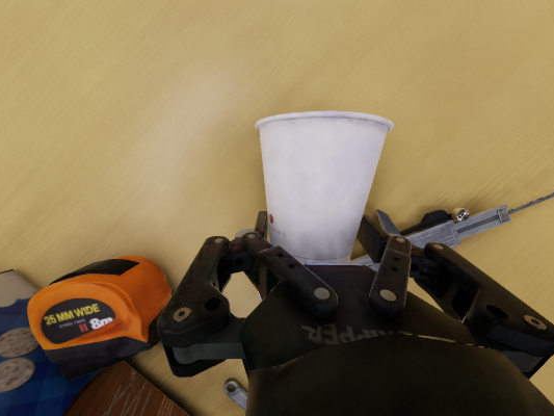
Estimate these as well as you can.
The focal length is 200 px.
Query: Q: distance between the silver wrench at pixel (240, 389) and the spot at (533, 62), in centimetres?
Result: 41.4
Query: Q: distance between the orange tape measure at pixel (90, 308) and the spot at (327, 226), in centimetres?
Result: 17.6
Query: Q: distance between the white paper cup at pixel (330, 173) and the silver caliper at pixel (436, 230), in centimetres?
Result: 13.6
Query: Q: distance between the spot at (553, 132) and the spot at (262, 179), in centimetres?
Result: 27.6
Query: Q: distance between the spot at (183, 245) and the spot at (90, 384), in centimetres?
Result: 12.8
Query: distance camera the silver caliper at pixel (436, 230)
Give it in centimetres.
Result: 17.3
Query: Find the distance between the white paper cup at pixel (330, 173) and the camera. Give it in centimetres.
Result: 10.9
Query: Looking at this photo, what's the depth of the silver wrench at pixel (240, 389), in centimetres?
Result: 19.7
